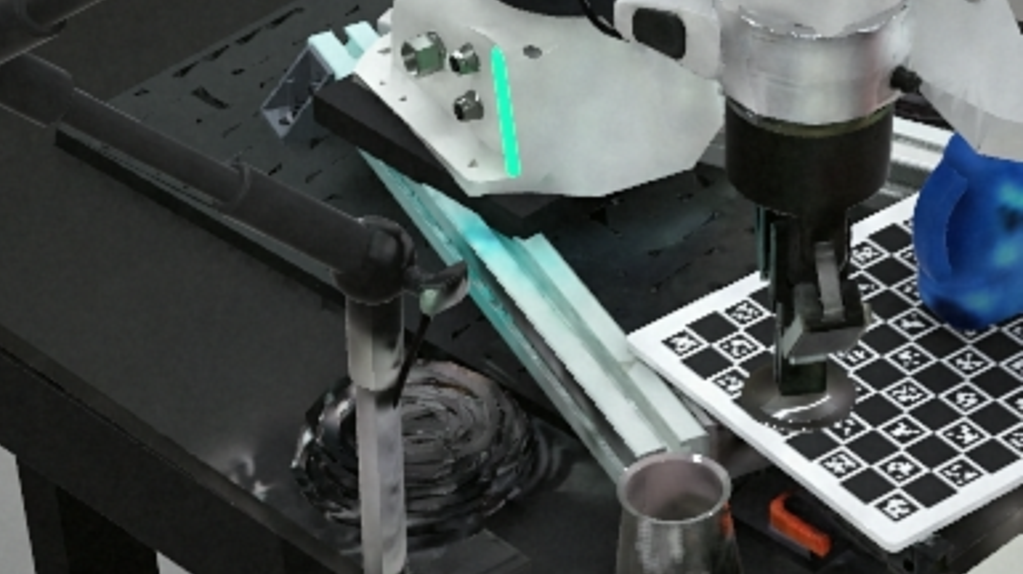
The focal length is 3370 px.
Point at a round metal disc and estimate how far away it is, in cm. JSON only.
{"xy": [833, 405], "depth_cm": 158.4}
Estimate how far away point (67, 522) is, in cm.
246.2
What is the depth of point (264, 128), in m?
2.011
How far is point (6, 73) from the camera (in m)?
1.371
